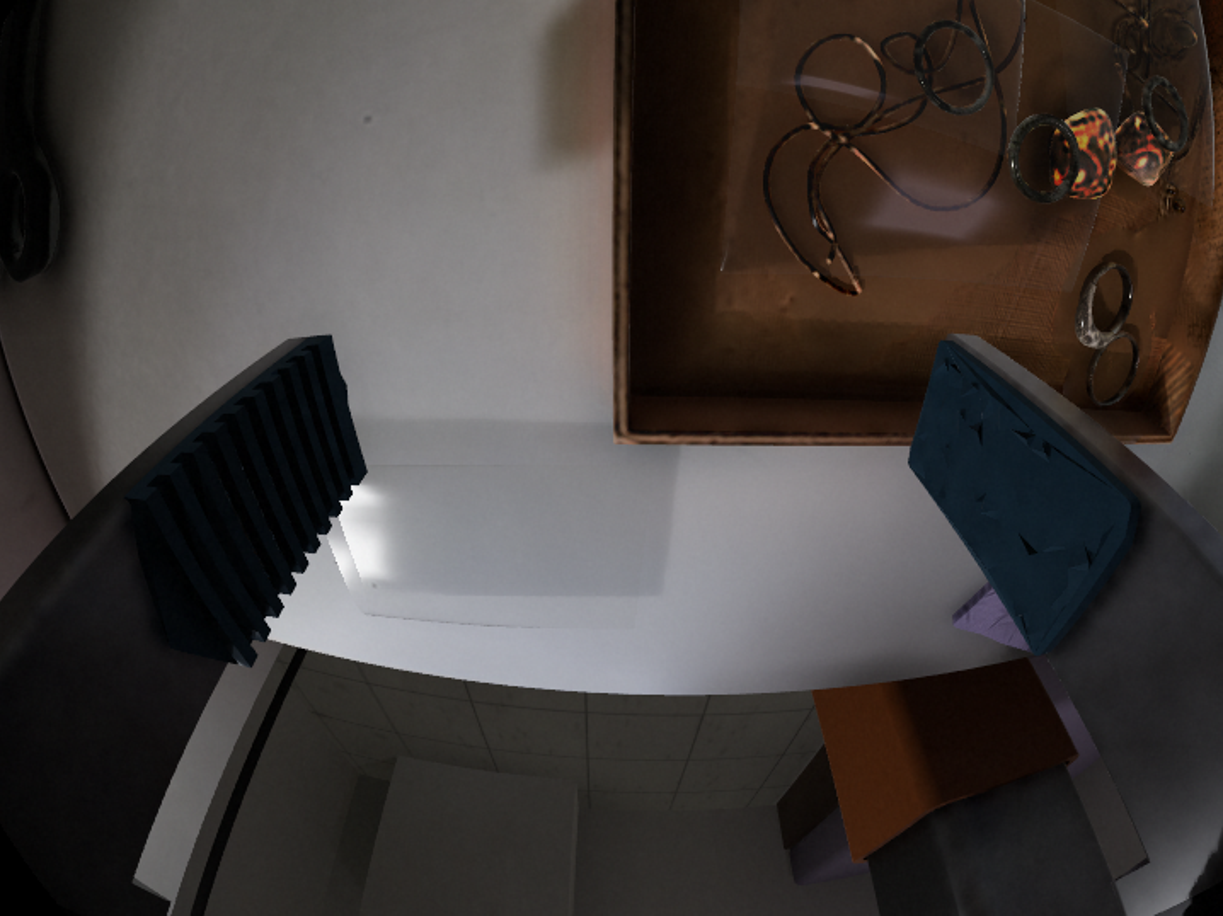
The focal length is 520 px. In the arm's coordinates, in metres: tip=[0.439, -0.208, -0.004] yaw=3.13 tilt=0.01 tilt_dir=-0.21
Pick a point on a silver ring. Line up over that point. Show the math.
Silver ring: pixel (1106, 334)
Spot straight below the gripper: (634, 330)
Error right in the picture ≈ 0.119 m
Error up in the picture ≈ 0.007 m
Picture right, in the arm's axes = (cos(yaw), sin(yaw)) = (cos(3.13), sin(3.13)) = (-1.000, 0.012)
Picture up, in the arm's axes = (-sin(yaw), cos(yaw)) = (-0.012, -1.000)
Move = error right × picture right + error up × picture up = 0.119 × (-1.000, 0.012) + 0.007 × (-0.012, -1.000) = (-0.119, -0.006) m
Target = tip + move = (0.439, -0.208) + (-0.119, -0.006) = (0.320, -0.214) m
Distance to move = √((-0.119)² + (-0.006)²) = 0.119 m
Lined up already (within 0.02 m)? 0.119 ≥ 0.02, so no
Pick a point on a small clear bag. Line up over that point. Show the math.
Small clear bag: pixel (503, 543)
Spot straight below the gripper: (634, 330)
Error right in the picture ≈ -0.030 m
Error up in the picture ≈ -0.049 m
Picture right, in the arm's axes = (cos(yaw), sin(yaw)) = (cos(3.13), sin(3.13)) = (-1.000, 0.012)
Picture up, in the arm's axes = (-sin(yaw), cos(yaw)) = (-0.012, -1.000)
Move = error right × picture right + error up × picture up = -0.030 × (-1.000, 0.012) + (-0.049) × (-0.012, -1.000) = (0.031, 0.049) m
Target = tip + move = (0.439, -0.208) + (0.031, 0.049) = (0.470, -0.159) m
Distance to move = √(0.031² + 0.049²) = 0.058 m
Lined up already (within 0.02 m)? 0.058 ≥ 0.02, so no
